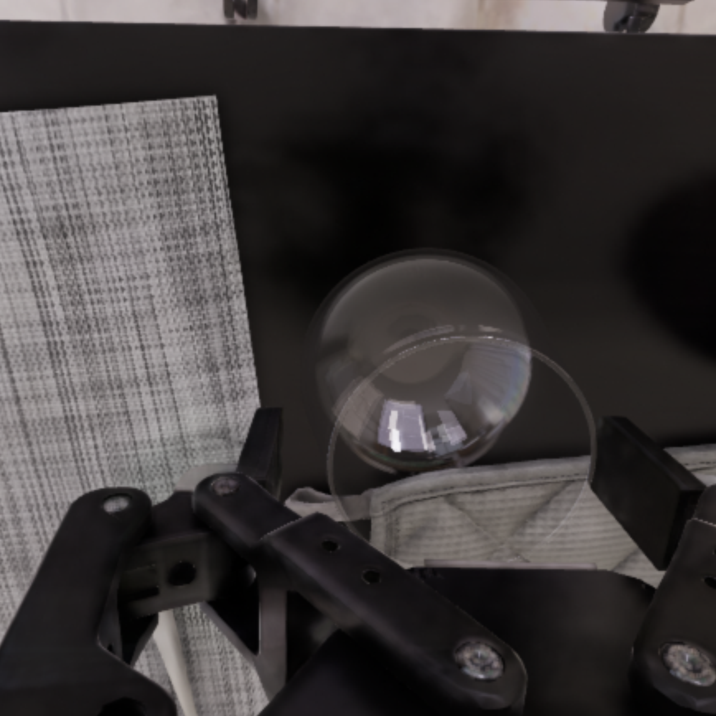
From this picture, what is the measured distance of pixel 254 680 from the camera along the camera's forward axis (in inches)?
11.99

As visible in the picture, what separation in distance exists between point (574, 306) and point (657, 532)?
0.443 feet

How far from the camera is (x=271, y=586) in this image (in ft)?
0.298

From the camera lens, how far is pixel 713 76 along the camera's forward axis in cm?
22.2

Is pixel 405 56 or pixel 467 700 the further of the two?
pixel 405 56

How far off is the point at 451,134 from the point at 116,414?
7.23 inches

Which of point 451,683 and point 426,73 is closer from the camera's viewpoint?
point 451,683

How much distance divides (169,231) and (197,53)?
6.6cm

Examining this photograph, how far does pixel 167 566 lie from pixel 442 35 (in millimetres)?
202

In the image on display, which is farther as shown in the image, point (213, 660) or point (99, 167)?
point (213, 660)

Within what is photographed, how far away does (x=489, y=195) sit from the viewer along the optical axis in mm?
232

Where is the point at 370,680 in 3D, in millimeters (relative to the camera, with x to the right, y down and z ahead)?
(1, 41, 74)

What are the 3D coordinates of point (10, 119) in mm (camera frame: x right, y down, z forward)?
(-129, -89, 211)

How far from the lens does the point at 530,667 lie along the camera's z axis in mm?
76

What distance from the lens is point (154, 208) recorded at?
22.4cm

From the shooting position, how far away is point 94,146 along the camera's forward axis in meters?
0.215

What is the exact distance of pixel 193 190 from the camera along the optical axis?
22.4 centimetres
